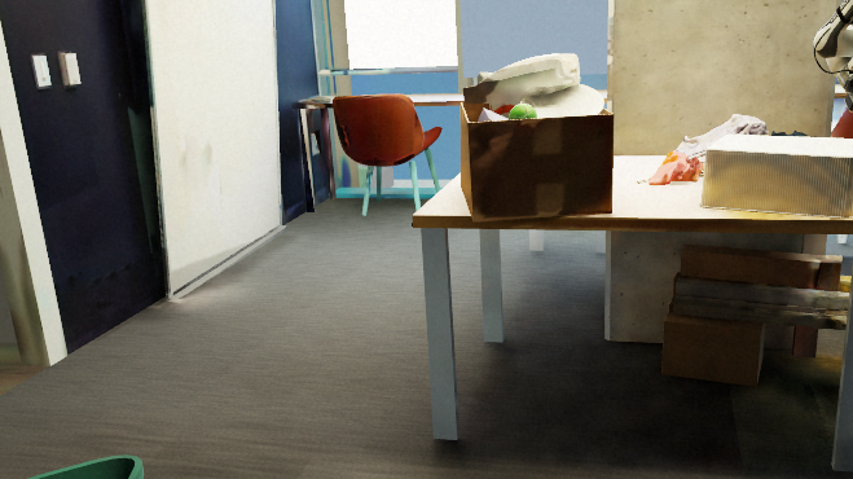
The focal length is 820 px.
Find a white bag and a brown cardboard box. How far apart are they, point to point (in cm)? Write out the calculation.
White bag: at (509, 91), depth ≈ 232.3 cm
Brown cardboard box: at (557, 180), depth ≈ 216.2 cm
Gap in the image plane ≈ 29.3 cm
Depth gap = 232.3 − 216.2 = 16.1 cm
Distance = √(gap in the image plane² + depth gap²) = √(29.3² + 16.1²) = 33.4 cm
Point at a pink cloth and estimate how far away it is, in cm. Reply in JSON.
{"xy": [681, 167], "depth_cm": 250.8}
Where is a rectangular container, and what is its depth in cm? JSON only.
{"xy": [763, 184], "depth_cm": 212.4}
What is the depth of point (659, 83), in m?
2.911
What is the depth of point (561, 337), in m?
3.300
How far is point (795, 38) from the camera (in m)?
2.768
